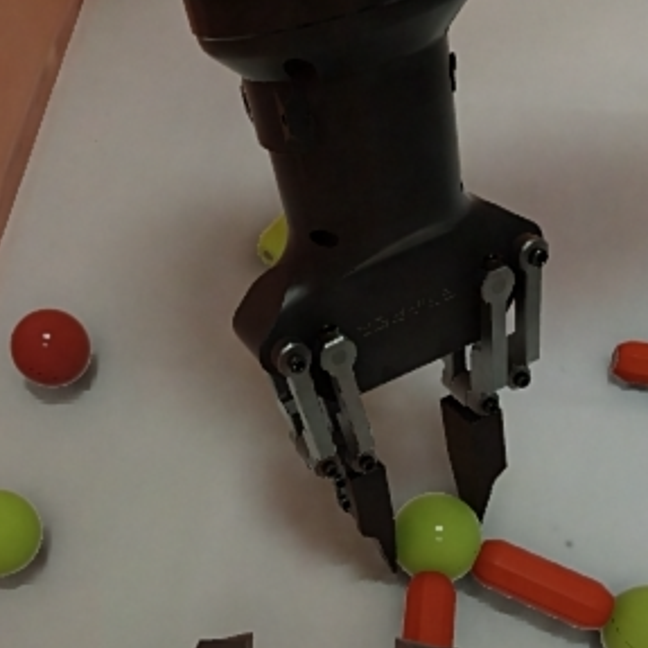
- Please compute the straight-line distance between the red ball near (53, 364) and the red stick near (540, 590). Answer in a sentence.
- The direct distance between the red ball near (53, 364) and the red stick near (540, 590) works out to 21.6 centimeters.
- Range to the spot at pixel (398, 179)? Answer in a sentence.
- In camera coordinates, the spot at pixel (398, 179) has a depth of 19.4 centimeters.
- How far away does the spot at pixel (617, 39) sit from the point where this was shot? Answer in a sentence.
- The range from the camera to the spot at pixel (617, 39) is 48.1 centimeters.
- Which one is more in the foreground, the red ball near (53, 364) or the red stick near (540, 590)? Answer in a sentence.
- From the camera's viewpoint, the closer of the red ball near (53, 364) and the red stick near (540, 590) is the red stick.
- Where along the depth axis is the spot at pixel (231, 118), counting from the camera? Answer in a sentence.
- Along the camera's viewing axis, the spot at pixel (231, 118) is 44.4 centimeters out.
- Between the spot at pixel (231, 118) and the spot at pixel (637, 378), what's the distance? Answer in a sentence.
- Between the spot at pixel (231, 118) and the spot at pixel (637, 378), the distance is 25.4 centimeters.
